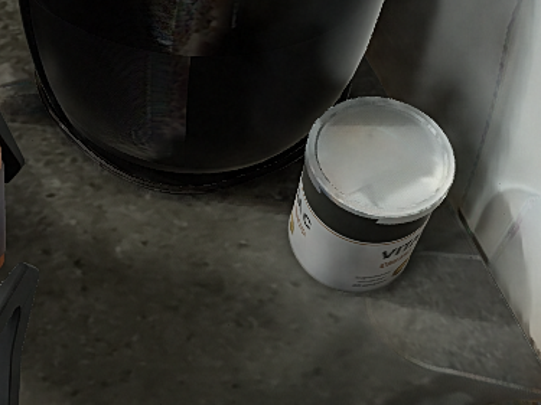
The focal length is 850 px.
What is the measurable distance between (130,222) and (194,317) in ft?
0.298

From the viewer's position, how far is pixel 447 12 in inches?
24.58

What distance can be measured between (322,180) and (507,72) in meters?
0.148

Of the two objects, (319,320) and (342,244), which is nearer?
(342,244)

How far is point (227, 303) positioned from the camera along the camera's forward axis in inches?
23.44

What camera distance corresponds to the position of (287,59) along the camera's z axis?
540 mm

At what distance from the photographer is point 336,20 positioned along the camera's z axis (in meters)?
0.539

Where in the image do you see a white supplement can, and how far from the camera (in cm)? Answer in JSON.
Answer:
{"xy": [364, 250], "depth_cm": 56.0}

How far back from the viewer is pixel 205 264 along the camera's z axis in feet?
2.005

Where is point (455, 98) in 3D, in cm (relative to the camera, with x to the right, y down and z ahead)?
(13.6, -7.6, 64.2)

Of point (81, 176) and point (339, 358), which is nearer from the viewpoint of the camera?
point (339, 358)

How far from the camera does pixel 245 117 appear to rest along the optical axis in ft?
1.882

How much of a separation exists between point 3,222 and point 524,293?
0.423 metres

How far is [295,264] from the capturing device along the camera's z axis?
0.620 metres

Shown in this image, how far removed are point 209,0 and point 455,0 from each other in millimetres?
209

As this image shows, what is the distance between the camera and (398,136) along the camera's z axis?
0.563 metres

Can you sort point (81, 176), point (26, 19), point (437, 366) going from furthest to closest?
point (81, 176) > point (437, 366) > point (26, 19)

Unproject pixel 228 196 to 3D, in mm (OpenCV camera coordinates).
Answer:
(-32, -4, 647)
